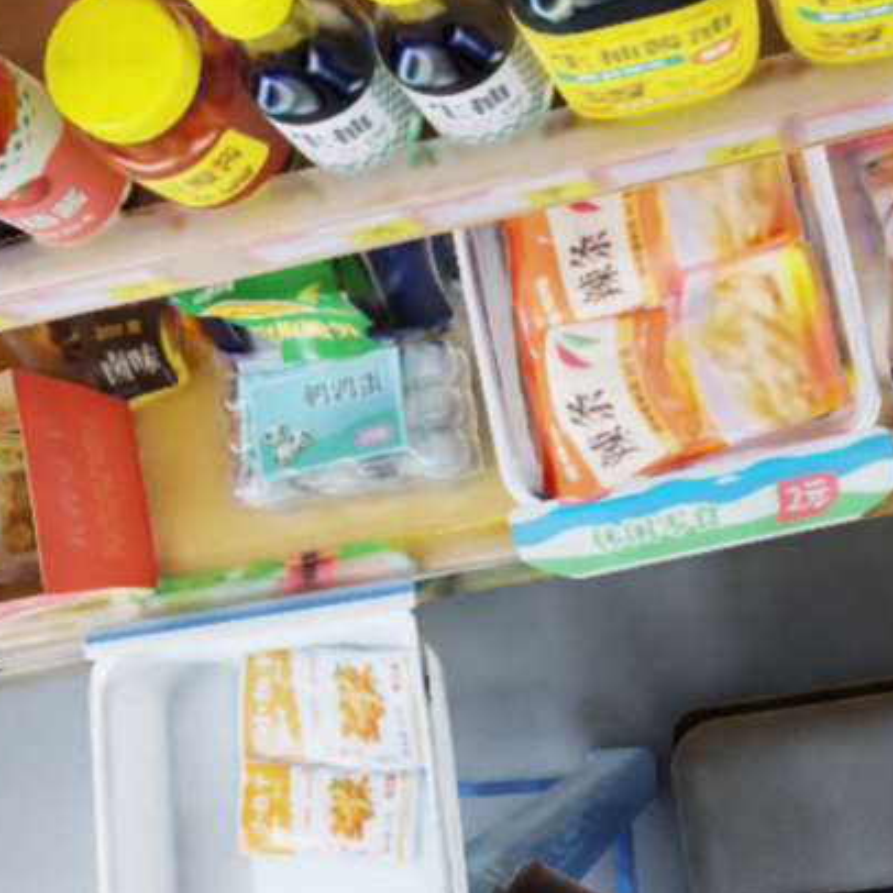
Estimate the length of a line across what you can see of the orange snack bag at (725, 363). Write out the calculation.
Actual size ≈ 17.3 cm
Edges: (537, 417), (833, 333)
Size in the image = √((833 − 537)² + (417 − 333)²) = 308 px
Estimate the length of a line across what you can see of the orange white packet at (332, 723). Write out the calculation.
Actual size ≈ 7.4 cm
Edges: (332, 647), (332, 765)
Size in the image = 765 − 647 = 118 px
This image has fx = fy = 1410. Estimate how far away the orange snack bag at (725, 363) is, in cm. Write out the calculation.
Depth = focal length × actual size / size in the image = 1410 × 17.3 / 308 = 79.2 cm
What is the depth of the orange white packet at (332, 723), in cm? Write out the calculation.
Depth = focal length × actual size / size in the image = 1410 × 7.4 / 118 = 88.4 cm
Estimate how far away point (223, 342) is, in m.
0.861
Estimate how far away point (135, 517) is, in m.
0.897
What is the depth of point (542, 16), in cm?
44.2
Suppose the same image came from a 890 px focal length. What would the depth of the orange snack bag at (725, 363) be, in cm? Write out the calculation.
Depth = focal length × actual size / size in the image = 890 × 17.3 / 308 = 50.0 cm
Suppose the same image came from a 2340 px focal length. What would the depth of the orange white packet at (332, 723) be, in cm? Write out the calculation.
Depth = focal length × actual size / size in the image = 2340 × 7.4 / 118 = 146.7 cm
